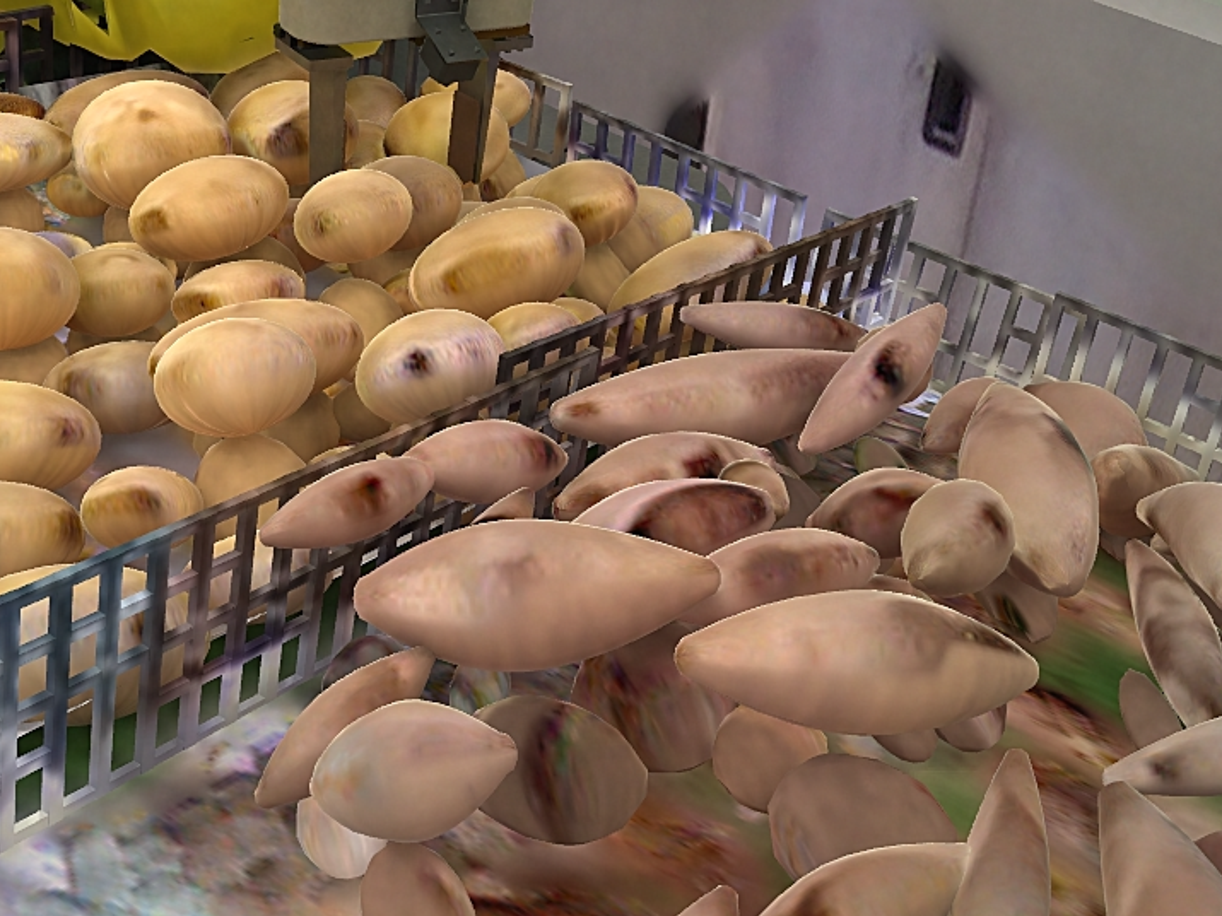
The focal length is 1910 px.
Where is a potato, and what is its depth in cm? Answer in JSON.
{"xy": [199, 204], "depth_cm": 96.1}
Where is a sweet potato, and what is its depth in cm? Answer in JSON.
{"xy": [475, 607], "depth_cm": 67.4}
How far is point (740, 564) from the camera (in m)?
0.712
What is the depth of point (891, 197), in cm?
212.5
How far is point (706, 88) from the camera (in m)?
2.206
